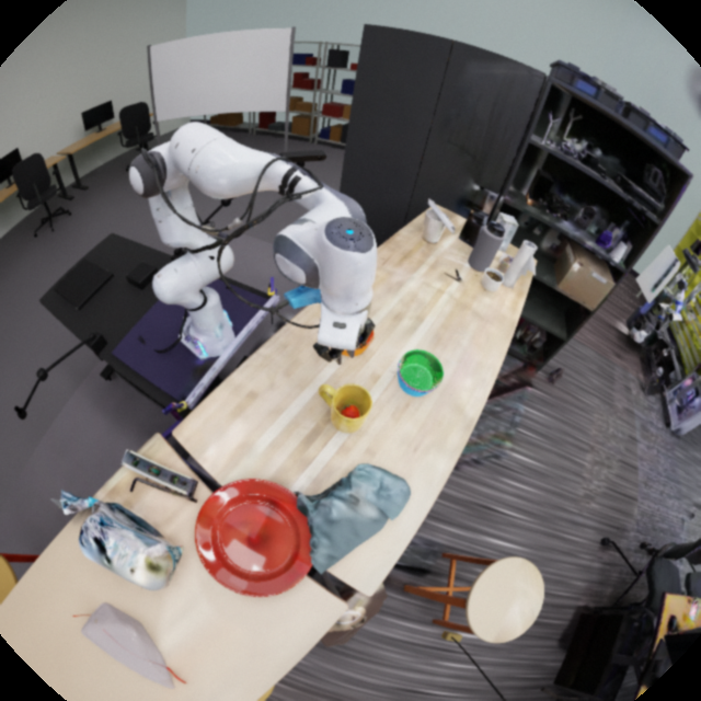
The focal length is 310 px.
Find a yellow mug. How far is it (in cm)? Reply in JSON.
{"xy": [348, 425], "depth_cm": 66.6}
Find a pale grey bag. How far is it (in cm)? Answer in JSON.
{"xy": [121, 617], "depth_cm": 34.0}
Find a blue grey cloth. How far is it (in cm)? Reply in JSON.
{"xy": [351, 521], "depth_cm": 57.9}
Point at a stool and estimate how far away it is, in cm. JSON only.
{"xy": [506, 595], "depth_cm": 74.3}
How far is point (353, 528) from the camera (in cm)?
57.9
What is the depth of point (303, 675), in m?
0.89
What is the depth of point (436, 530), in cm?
142.5
